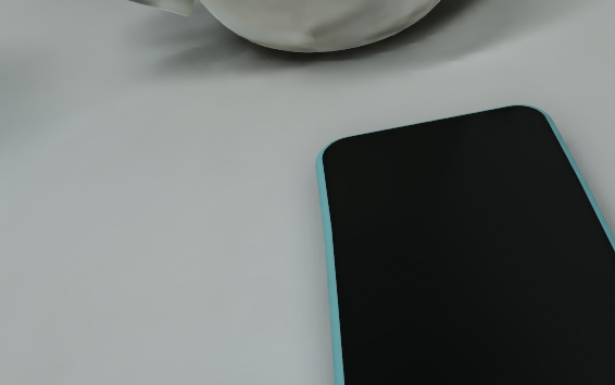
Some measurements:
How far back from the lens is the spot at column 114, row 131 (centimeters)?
29.6
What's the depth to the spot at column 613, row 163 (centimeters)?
23.5
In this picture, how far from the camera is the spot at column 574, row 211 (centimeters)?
20.7
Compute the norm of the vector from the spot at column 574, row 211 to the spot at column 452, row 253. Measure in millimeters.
33
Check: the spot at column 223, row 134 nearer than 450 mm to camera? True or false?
True.
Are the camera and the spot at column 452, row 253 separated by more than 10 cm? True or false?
True.
